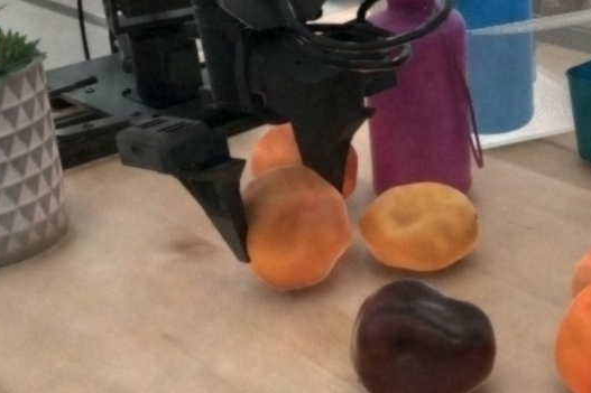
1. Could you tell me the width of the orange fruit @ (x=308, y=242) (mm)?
63
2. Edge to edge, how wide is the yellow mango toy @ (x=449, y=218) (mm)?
76
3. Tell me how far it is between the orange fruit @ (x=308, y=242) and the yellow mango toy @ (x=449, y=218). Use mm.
91
